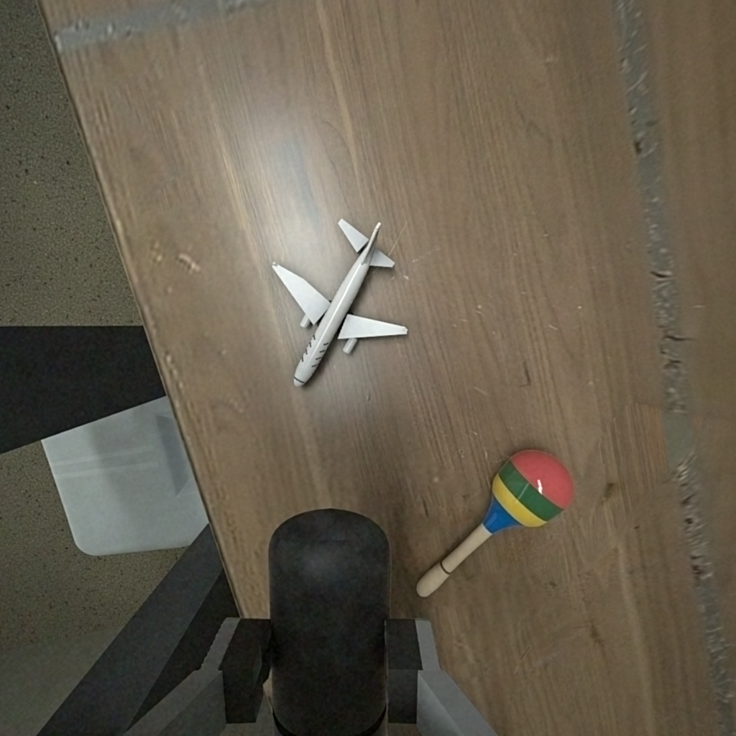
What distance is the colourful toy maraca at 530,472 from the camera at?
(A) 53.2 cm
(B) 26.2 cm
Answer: B
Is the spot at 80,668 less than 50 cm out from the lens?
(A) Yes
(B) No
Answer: B
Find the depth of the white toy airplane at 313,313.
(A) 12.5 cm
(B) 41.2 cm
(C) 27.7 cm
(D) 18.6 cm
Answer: C
